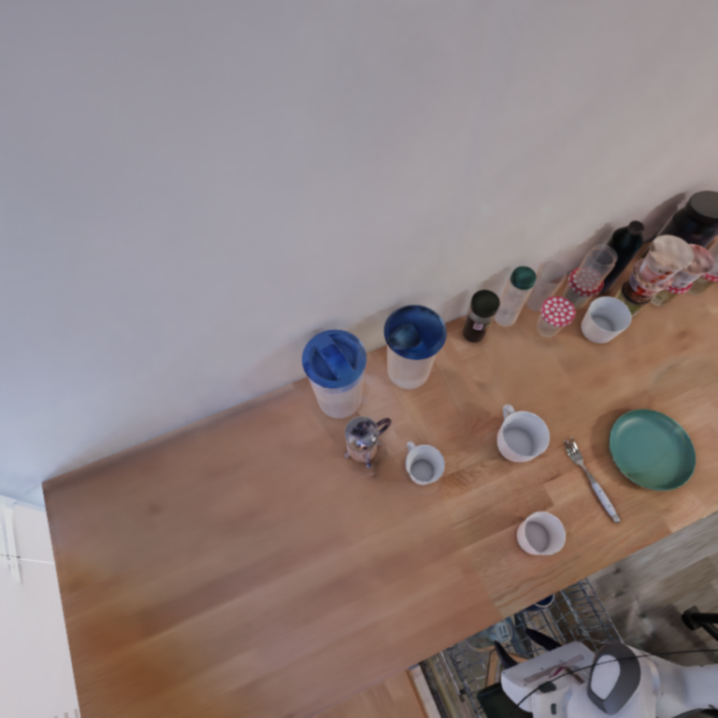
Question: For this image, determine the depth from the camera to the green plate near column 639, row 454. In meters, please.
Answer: Maybe 1.181 m.

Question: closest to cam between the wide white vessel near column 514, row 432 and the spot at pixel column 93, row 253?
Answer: Should be the spot at pixel column 93, row 253.

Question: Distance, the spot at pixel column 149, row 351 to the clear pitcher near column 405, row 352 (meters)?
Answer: Around 0.492 m, point to point.

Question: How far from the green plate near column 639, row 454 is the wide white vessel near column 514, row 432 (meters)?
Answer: Around 0.283 m, point to point.

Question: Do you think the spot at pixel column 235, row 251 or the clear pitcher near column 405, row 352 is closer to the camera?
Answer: I'd say the spot at pixel column 235, row 251.

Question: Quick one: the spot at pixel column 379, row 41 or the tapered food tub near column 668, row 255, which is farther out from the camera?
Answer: The tapered food tub near column 668, row 255 is the farther one.

